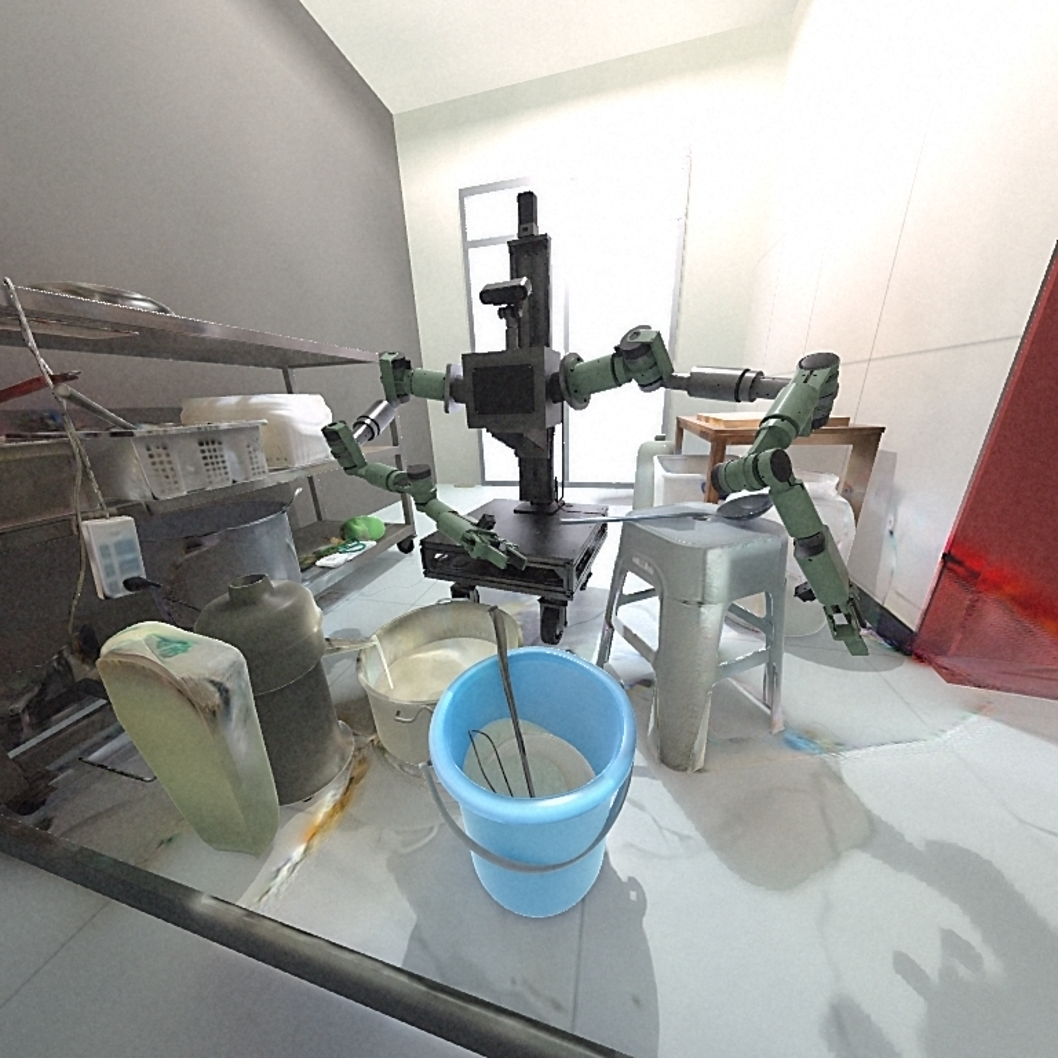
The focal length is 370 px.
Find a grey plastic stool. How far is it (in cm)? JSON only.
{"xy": [696, 548], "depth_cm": 72.3}
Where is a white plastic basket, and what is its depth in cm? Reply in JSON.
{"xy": [117, 458], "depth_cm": 85.0}
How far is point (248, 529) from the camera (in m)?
1.13
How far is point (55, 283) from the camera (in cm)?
89.4
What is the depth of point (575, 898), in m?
0.59
